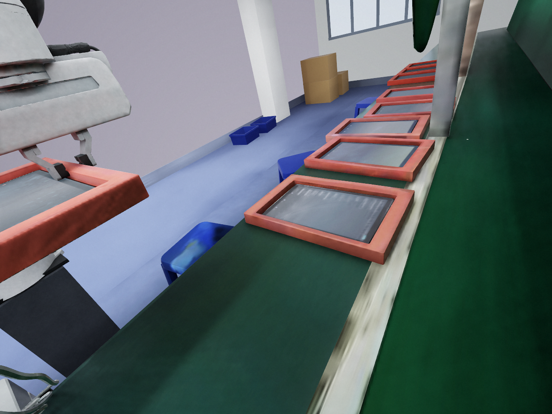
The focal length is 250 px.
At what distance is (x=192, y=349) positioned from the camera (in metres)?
0.34

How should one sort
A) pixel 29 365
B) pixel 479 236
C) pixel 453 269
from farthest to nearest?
pixel 29 365 > pixel 479 236 > pixel 453 269

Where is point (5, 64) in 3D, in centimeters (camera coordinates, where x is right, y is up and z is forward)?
(-25.9, 13.7, 23.9)

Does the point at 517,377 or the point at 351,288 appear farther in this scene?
the point at 351,288

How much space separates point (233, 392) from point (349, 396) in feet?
0.42

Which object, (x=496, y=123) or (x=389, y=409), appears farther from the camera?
(x=496, y=123)

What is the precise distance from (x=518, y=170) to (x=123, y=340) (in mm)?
828

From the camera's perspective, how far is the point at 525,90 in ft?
3.21

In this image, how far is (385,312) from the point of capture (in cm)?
32.8

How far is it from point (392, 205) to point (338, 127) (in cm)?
56.7

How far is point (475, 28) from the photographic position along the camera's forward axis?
1226 mm

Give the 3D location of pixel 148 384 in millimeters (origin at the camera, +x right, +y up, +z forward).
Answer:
(-159, -221, 312)

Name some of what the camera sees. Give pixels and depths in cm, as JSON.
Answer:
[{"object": "red case", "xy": [24, 248], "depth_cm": 18.6}]

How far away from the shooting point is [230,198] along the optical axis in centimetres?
230.3

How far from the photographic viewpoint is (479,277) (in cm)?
35.2

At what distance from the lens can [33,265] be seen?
1.780ft

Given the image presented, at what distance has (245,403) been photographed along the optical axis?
274 mm

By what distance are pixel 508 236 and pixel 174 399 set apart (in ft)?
1.76
